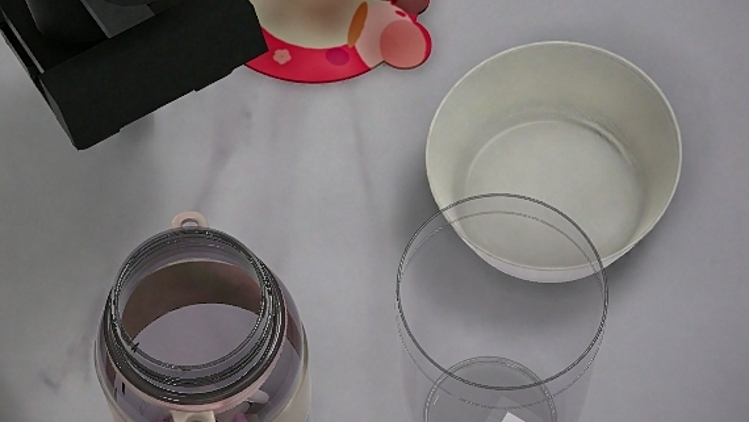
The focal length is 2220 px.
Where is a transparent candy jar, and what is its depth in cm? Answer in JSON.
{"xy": [172, 325], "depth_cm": 95.8}
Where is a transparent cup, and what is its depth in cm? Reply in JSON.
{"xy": [475, 356], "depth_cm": 103.0}
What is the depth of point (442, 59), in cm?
110.5
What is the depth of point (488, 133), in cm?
108.1
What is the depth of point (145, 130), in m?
1.099
